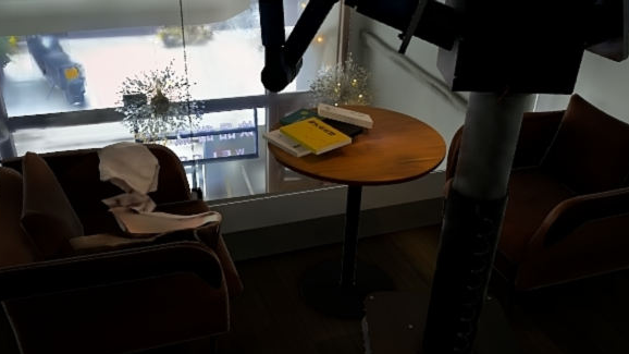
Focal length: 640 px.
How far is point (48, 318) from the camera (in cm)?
198.1
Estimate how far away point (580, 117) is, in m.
2.892
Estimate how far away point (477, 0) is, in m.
1.363
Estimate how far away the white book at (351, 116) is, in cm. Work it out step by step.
Real span ≈ 22.5 cm
Opposite edges: (317, 108), (373, 122)
Span in pixels = √((373 - 317)² + (122 - 108)²) = 58 px
Depth = focal length · real span / span in pixels = 640 · 22.5 / 58 = 248.3 cm
